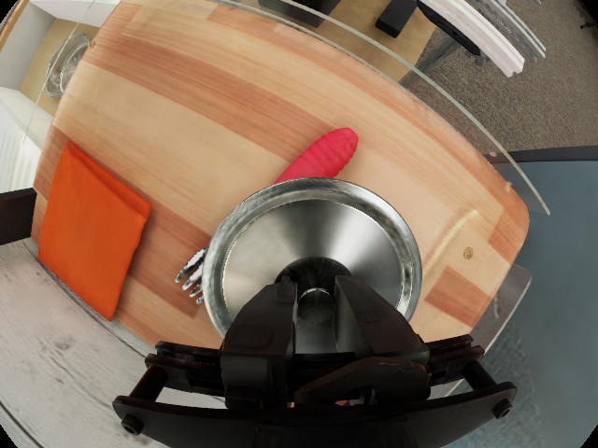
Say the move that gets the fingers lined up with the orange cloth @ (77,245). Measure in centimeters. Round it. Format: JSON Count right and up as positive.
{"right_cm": -17, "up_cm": 1}
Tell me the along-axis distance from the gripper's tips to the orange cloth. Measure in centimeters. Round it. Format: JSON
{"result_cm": 4}
